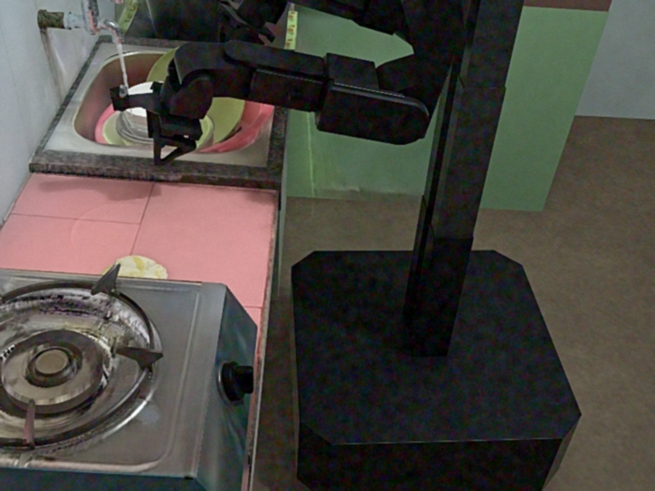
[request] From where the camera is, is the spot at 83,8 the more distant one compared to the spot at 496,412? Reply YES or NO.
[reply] NO
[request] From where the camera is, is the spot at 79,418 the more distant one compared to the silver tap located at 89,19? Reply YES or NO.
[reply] NO
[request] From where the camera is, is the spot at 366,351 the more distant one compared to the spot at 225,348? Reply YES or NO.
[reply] YES
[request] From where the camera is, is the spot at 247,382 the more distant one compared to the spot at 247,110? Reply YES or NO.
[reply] NO
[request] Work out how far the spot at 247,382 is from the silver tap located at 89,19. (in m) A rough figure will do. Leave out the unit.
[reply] 0.7
